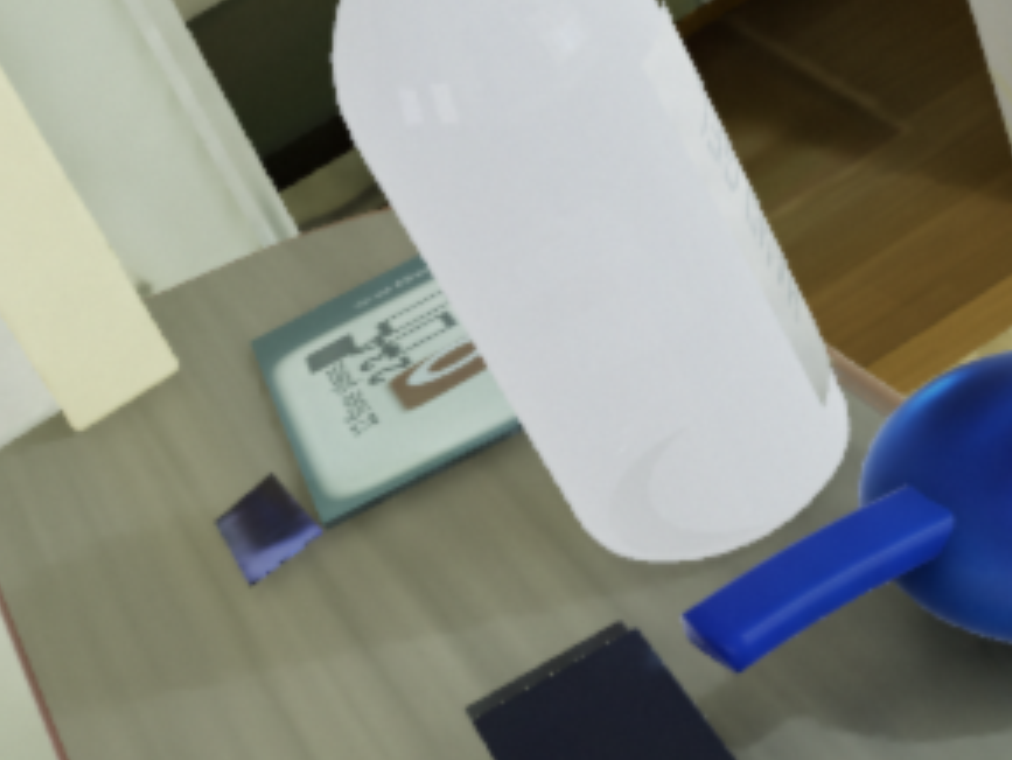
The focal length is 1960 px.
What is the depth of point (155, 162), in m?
1.936
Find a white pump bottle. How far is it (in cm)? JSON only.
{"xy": [534, 92], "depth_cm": 45.5}
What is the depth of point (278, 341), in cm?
73.5
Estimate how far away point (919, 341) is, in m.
2.242
